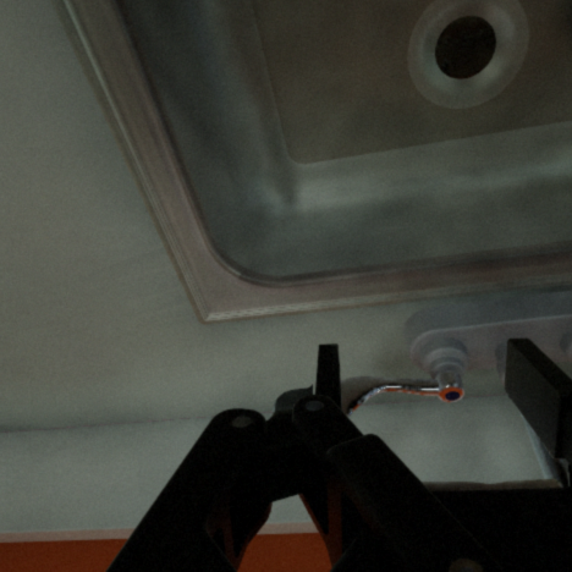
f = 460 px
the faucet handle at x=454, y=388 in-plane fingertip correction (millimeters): 53 to the right, 85 down
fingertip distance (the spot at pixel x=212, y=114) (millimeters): 266
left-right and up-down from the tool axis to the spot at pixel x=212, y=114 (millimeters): 124 to the left, 99 up
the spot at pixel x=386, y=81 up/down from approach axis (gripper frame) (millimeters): 126 up
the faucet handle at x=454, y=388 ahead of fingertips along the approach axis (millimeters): 128
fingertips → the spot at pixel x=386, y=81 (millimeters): 270
